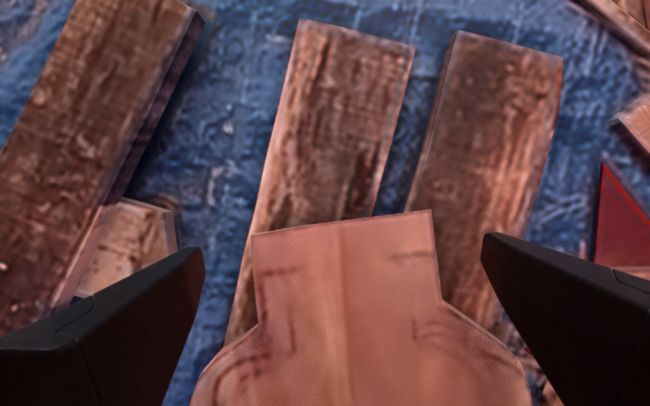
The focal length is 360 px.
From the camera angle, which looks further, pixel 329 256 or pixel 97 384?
pixel 329 256

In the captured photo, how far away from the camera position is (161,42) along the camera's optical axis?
0.501 feet

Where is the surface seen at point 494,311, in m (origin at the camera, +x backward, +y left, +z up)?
(-0.163, -0.076, -0.048)

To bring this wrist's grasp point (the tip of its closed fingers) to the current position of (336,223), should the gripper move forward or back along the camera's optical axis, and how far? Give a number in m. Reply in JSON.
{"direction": "forward", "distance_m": 0.037}

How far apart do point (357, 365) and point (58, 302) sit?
13.3cm

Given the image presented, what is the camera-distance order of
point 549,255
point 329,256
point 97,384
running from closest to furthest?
point 97,384 → point 549,255 → point 329,256

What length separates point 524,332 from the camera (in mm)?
94

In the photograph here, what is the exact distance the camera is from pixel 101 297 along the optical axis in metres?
0.075

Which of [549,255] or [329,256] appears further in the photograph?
[329,256]

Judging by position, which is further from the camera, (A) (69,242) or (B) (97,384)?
(A) (69,242)

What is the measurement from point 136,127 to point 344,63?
0.307 feet

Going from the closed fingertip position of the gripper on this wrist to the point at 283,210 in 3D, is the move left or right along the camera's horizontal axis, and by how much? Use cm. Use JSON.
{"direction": "left", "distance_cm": 2.5}

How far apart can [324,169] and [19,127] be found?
131 mm

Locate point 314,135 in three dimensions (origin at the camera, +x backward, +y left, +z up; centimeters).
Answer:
(-16.2, 0.5, 3.0)

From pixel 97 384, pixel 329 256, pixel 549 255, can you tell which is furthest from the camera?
pixel 329 256

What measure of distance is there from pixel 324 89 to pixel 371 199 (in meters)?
0.053

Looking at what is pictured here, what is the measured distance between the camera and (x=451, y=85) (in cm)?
15.9

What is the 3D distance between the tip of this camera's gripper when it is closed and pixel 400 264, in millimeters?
48

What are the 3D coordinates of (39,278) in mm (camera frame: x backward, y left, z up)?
(-157, 123, -33)

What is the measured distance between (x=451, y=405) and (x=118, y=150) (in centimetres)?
17.8

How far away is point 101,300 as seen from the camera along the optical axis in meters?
0.074

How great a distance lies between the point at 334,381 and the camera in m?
0.153

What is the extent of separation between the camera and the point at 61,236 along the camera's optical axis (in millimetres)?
157

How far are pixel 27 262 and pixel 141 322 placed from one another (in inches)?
4.74

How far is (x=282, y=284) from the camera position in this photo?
15.2 centimetres

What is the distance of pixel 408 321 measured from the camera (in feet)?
0.501

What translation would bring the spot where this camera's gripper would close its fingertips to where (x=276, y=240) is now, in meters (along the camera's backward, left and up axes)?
(-0.039, 0.026, 0.001)
